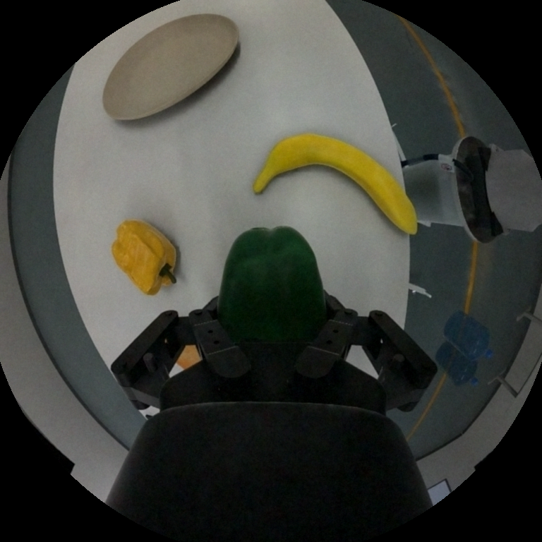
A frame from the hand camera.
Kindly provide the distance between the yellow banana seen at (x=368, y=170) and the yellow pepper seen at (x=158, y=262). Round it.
Estimated: 23 cm.
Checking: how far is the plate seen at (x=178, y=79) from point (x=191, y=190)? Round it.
Straight line: 18 cm.
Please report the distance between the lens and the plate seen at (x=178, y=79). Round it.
About 15 cm from the camera.
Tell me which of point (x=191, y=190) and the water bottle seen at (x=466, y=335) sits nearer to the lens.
Point (x=191, y=190) is closest.
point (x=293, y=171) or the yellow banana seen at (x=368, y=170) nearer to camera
It's the yellow banana seen at (x=368, y=170).
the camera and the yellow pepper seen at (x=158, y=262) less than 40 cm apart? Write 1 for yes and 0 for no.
1
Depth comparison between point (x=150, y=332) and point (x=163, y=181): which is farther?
Point (x=163, y=181) is more distant.
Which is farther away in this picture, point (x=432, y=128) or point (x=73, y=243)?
The farther one is point (x=432, y=128).
